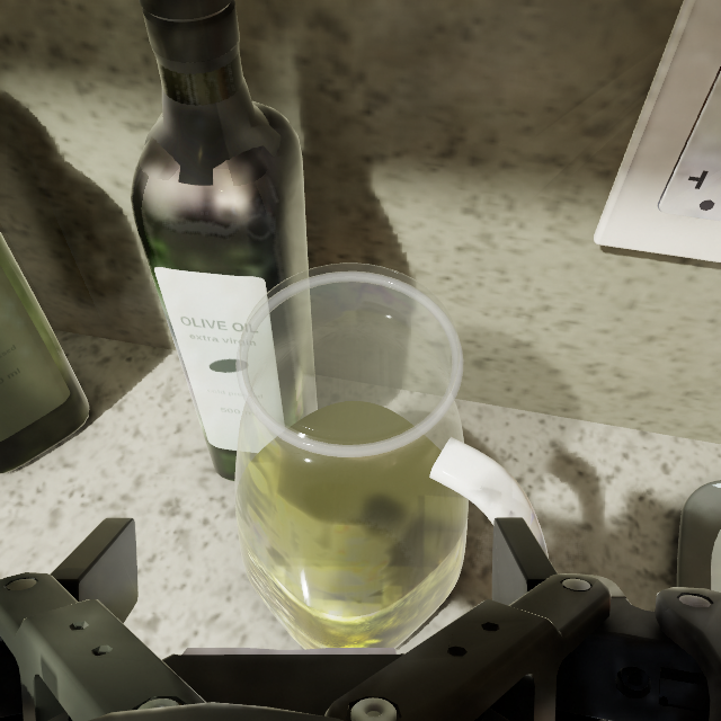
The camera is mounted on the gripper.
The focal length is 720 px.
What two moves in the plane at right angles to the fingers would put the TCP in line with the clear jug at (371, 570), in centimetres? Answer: right by 1.5 / down by 3.8
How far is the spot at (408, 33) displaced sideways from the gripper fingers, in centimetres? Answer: right by 2.8
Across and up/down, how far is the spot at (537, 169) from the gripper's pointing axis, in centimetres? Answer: right by 8.3 / up by 10.9
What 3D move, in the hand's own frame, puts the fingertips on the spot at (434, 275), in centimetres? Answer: right by 4.7 / up by 6.6 / forward by 17.3
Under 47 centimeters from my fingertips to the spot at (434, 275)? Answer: yes
